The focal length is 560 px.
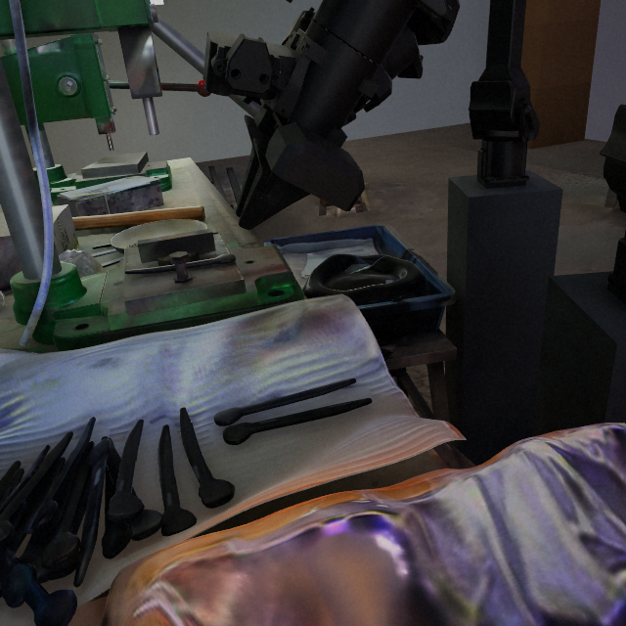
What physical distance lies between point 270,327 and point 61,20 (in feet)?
0.896

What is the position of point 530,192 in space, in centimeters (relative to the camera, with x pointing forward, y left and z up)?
(84.3, -32.6, 18.1)

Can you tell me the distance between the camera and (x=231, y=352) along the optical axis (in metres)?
0.406

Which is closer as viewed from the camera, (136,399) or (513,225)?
(136,399)

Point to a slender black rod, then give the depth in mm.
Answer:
(119, 506), 291 mm

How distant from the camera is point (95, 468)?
32.3 cm

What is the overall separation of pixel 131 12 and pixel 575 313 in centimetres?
43.6

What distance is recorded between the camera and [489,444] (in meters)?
1.045

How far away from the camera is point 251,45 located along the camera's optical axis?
0.348 metres

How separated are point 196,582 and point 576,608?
0.155m

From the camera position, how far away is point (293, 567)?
0.234 metres

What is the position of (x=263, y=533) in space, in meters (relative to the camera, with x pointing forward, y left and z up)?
(0.244, 0.021, -0.096)

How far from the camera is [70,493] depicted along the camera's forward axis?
31.3 cm

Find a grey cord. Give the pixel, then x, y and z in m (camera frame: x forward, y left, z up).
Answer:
(22, 41), at (0.403, 0.208, 0.194)

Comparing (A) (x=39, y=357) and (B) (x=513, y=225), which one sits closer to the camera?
(A) (x=39, y=357)

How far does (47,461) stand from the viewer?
1.110 ft

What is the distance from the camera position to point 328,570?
235 mm

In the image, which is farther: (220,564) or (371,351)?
(371,351)

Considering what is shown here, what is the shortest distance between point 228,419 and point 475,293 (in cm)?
64.2
